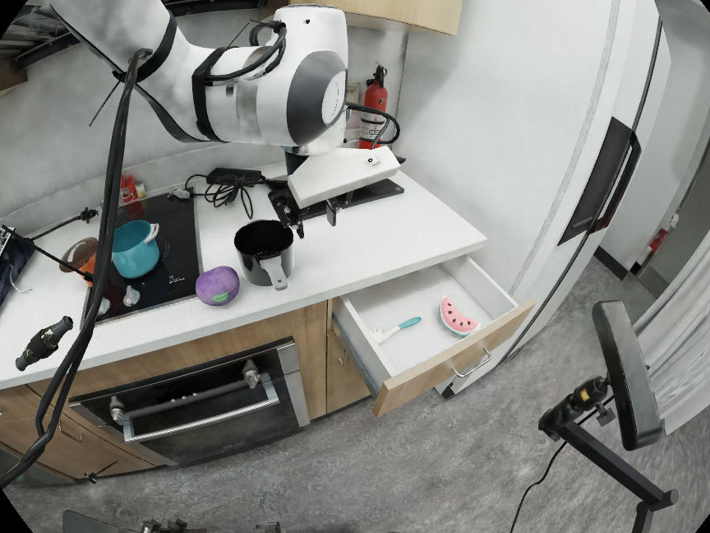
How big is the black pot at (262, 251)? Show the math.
True span: about 10.6 cm
Edges: (236, 255), (293, 253)
Span in the image = sqrt((293 - 236)^2 + (255 - 253)^2) = 57 px
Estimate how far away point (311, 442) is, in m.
1.069
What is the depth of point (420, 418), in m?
1.199
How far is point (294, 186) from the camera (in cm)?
30.3
